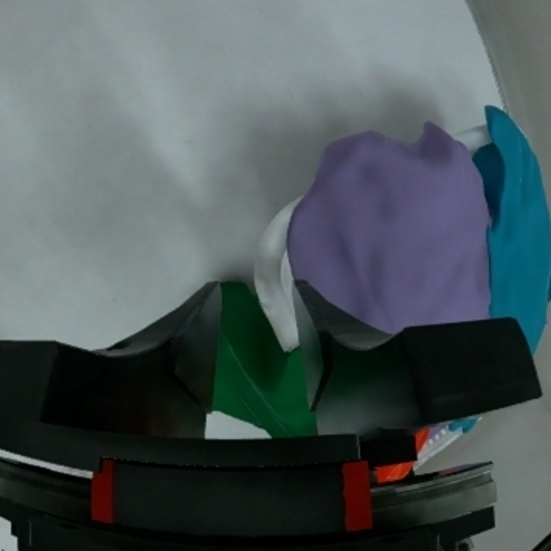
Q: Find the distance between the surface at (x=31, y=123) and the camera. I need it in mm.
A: 169
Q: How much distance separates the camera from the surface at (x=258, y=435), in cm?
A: 34.4
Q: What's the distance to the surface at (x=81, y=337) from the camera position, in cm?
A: 23.9
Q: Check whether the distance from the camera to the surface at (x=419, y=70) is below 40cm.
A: yes
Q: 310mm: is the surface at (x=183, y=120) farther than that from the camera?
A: no
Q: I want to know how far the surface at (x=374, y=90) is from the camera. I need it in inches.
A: 9.5
